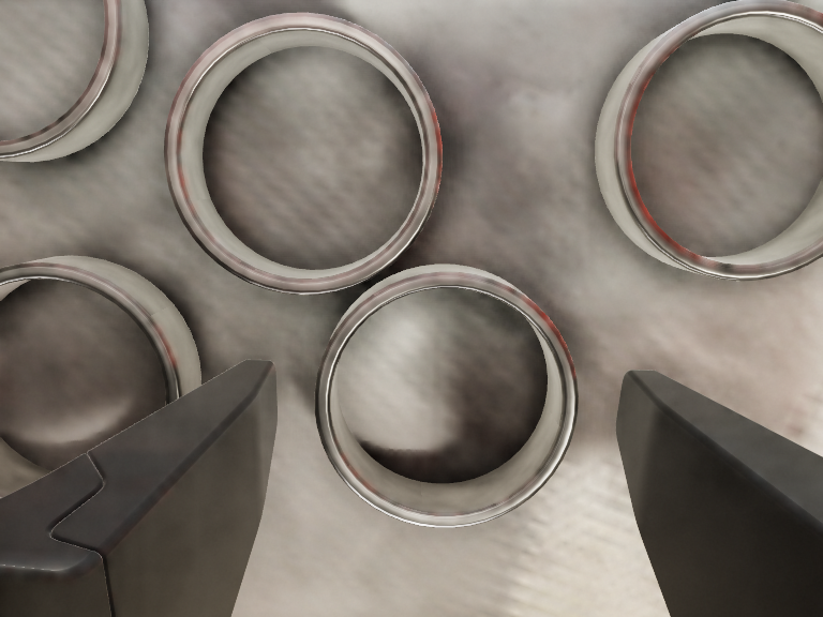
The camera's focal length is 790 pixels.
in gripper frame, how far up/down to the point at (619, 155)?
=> You'd move 3.3 centimetres up.
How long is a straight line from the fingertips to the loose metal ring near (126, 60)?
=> Around 6.5 centimetres, I'd say.
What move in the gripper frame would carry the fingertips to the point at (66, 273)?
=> It's 5.3 centimetres left, 1.7 centimetres up and 0.5 centimetres forward.
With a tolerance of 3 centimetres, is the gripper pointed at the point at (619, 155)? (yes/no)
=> No.
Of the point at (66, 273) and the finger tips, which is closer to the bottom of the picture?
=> The finger tips are closer to the bottom edge than the point at (66, 273).
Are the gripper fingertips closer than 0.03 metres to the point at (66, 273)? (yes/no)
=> No.
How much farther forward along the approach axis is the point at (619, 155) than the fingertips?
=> Something like 1.0 centimetres.
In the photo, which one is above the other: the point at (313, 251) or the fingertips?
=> In the photo, the point at (313, 251) is above the fingertips.
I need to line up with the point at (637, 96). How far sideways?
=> 2.5 centimetres right.
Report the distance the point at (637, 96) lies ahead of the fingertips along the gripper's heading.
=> 1.2 centimetres more.
